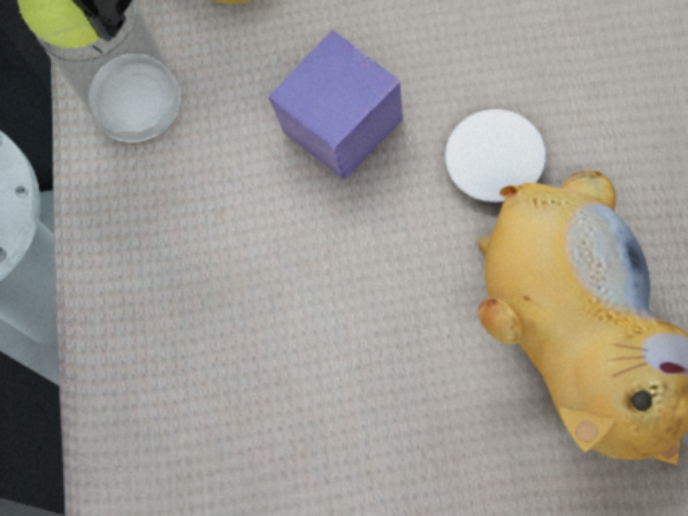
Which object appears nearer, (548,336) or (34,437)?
(548,336)

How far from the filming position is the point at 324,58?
0.89 meters

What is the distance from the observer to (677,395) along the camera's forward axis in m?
0.77

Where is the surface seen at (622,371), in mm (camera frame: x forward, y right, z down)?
(771, 183, 74)

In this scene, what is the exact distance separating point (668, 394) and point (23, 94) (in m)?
0.92

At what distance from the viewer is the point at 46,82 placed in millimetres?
1395

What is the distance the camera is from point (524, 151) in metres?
0.91

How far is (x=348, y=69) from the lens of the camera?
880mm

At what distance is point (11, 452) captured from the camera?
1120 millimetres

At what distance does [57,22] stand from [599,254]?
0.39 metres

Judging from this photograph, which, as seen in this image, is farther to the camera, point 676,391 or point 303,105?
point 303,105

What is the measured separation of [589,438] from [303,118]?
0.31 m

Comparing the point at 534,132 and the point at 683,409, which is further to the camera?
the point at 534,132

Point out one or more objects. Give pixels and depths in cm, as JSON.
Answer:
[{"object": "orange plush toy", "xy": [626, 384], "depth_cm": 76.9}, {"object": "white round lid", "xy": [512, 149], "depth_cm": 90.9}, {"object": "purple cube", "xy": [340, 126], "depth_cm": 86.5}]

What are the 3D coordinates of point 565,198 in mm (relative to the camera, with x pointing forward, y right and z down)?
(816, 153, -41)

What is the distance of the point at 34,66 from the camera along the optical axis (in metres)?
1.35

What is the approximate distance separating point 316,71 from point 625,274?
274 millimetres

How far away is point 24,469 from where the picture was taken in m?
1.15
